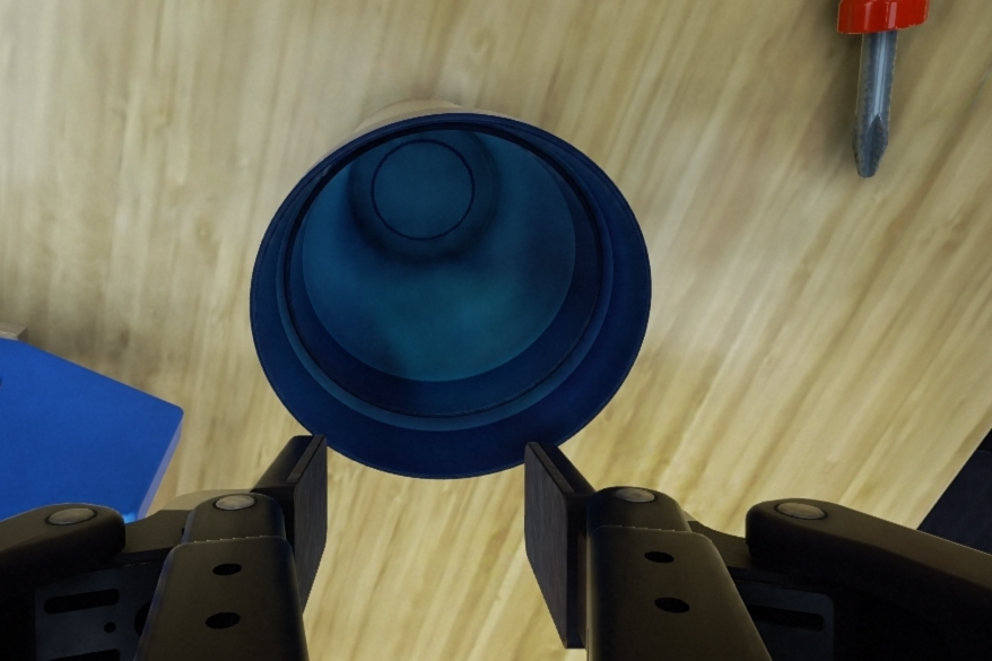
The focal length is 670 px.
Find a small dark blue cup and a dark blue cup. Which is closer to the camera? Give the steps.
Small dark blue cup: at (469, 232), depth ≈ 24.1 cm
Dark blue cup: at (631, 274), depth ≈ 14.7 cm
Depths: 14.7 < 24.1
Closer: dark blue cup
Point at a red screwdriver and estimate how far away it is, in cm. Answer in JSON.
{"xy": [889, 2], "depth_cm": 21.2}
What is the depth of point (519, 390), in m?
0.174
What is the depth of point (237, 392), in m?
0.287
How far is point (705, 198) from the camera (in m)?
0.261
